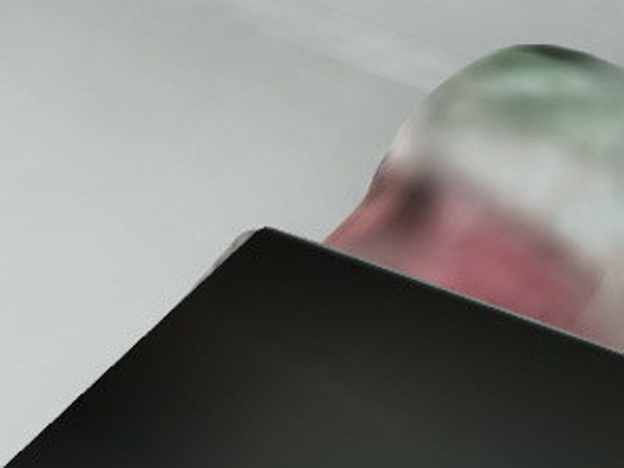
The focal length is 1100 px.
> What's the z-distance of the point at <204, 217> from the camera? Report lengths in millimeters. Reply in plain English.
217 millimeters.
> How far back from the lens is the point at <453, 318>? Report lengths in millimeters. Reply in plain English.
89 millimeters, roughly.
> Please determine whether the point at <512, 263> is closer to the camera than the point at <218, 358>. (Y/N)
N
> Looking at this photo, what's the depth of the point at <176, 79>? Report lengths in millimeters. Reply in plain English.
Estimated at 245 millimeters.
